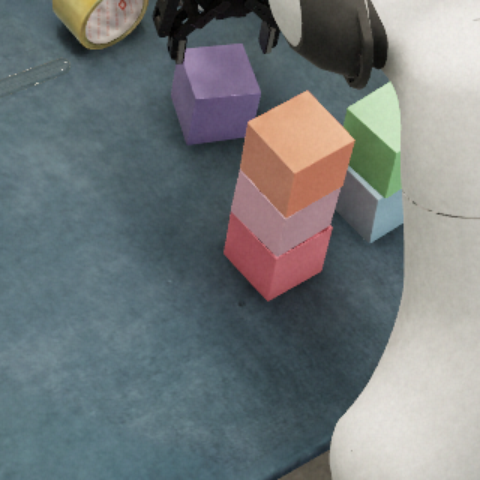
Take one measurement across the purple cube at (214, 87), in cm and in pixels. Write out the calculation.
True size ≈ 9.8 cm
Edge pixels: (209, 46), (222, 140)
Size in the image = sqrt((222 - 209)^2 + (140 - 46)^2) = 95 px
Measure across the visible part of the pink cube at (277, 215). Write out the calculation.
True size ≈ 9.6 cm
Edge pixels: (231, 207), (329, 225)
Size in the image = sqrt((329 - 231)^2 + (225 - 207)^2) = 100 px
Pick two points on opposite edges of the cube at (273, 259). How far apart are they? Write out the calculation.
True size ≈ 9.8 cm
Edge pixels: (223, 252), (322, 267)
Size in the image = sqrt((322 - 223)^2 + (267 - 252)^2) = 100 px
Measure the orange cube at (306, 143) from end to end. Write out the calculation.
True size ≈ 9.5 cm
Edge pixels: (258, 187), (334, 118)
Size in the image = sqrt((334 - 258)^2 + (187 - 118)^2) = 103 px
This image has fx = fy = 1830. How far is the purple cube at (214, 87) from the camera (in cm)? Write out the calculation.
Distance = focal length * true size / size in the image = 1830 * 9.8 / 95 = 188.8 cm
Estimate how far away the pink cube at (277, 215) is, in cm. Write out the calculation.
Distance = focal length * true size / size in the image = 1830 * 9.6 / 100 = 175.7 cm
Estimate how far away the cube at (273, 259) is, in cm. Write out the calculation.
Distance = focal length * true size / size in the image = 1830 * 9.8 / 100 = 179.3 cm
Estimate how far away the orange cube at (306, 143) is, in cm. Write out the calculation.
Distance = focal length * true size / size in the image = 1830 * 9.5 / 103 = 168.8 cm
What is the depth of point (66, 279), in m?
1.765
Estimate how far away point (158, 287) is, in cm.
177.3
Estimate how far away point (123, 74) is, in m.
1.939
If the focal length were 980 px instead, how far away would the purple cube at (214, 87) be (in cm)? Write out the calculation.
Distance = focal length * true size / size in the image = 980 * 9.8 / 95 = 101.1 cm
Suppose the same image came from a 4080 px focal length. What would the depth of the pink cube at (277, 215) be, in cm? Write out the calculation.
Distance = focal length * true size / size in the image = 4080 * 9.6 / 100 = 391.7 cm
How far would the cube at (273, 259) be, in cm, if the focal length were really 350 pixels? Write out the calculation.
Distance = focal length * true size / size in the image = 350 * 9.8 / 100 = 34.3 cm
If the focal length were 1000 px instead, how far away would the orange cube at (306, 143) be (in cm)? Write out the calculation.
Distance = focal length * true size / size in the image = 1000 * 9.5 / 103 = 92.2 cm
